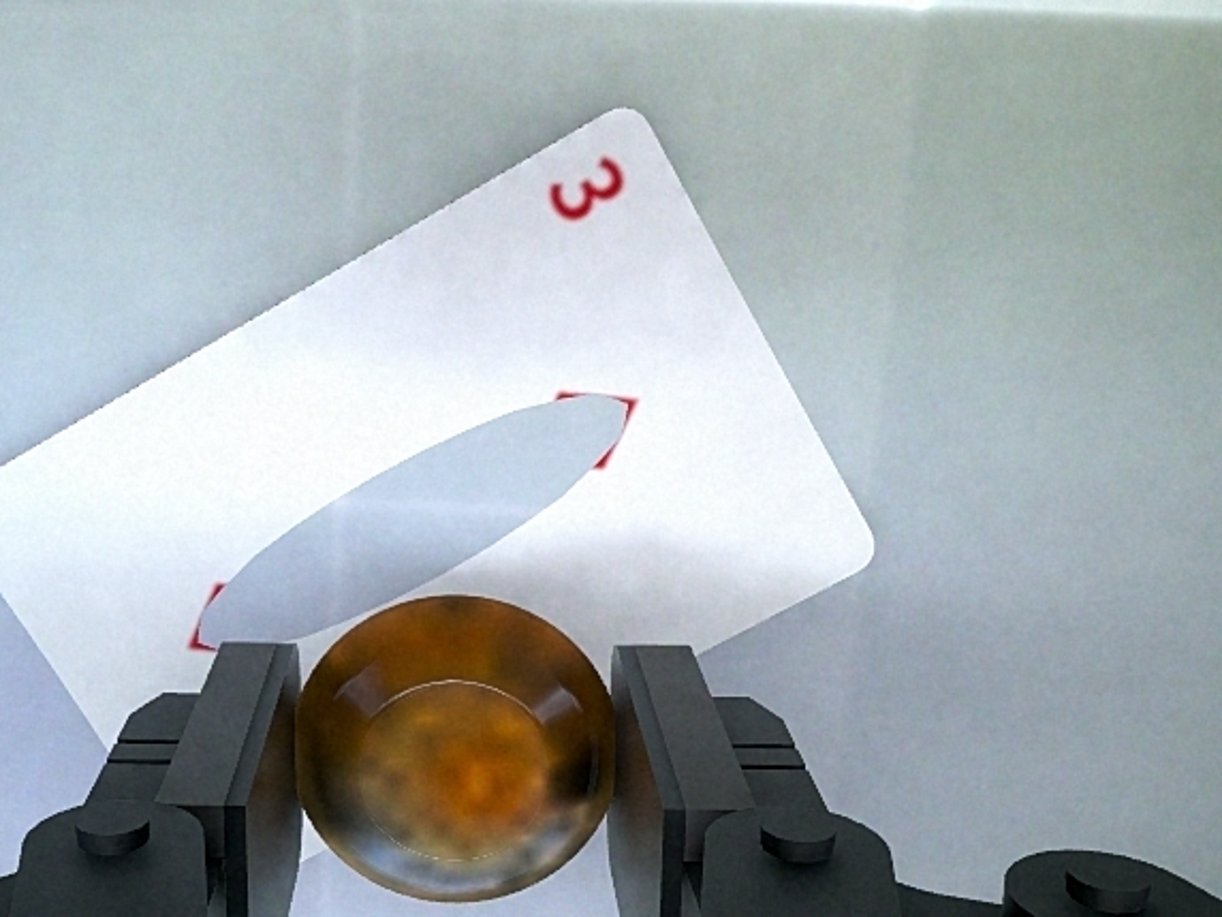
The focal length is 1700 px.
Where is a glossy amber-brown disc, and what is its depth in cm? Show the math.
Location: (394, 744)
Edge pixels: (294, 749), (614, 749)
Apparent size = 614 − 294 = 320 px
Actual size ≈ 2.9 cm
Distance = focal length × actual size ÷ apparent size = 1700 × 2.9 ÷ 320 = 15.4 cm
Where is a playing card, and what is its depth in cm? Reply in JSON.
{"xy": [599, 251], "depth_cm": 18.0}
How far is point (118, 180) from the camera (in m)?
0.18
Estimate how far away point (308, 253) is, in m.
0.18
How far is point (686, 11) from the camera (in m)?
0.17
